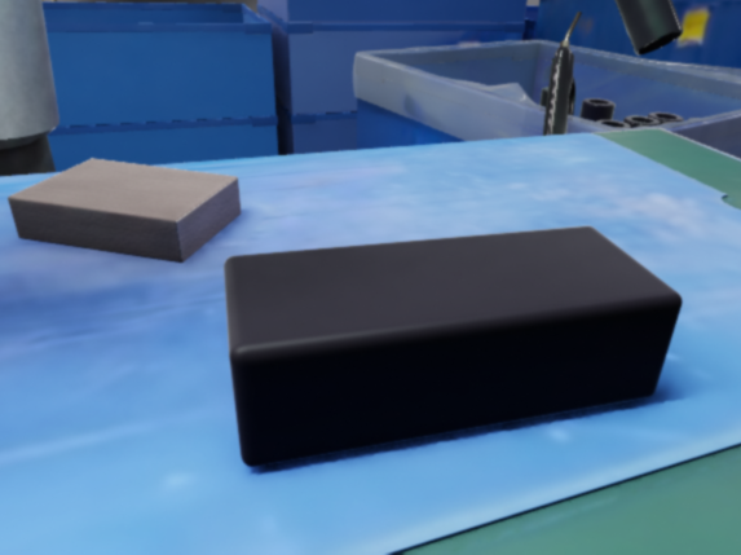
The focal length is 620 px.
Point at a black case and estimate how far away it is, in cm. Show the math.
Location: (581, 295)
Edge pixels: (230, 362), (676, 324)
Size in the image = sqrt((676 - 230)^2 + (362 - 324)^2) = 448 px
Physical size ≈ 15.1 cm
Depth = focal length * physical size / size in the image = 620 * 15.1 / 448 = 20.9 cm
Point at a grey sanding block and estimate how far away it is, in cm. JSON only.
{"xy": [43, 208], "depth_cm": 31.9}
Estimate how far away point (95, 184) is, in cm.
34.1
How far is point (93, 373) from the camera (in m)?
0.237
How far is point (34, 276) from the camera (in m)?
0.299
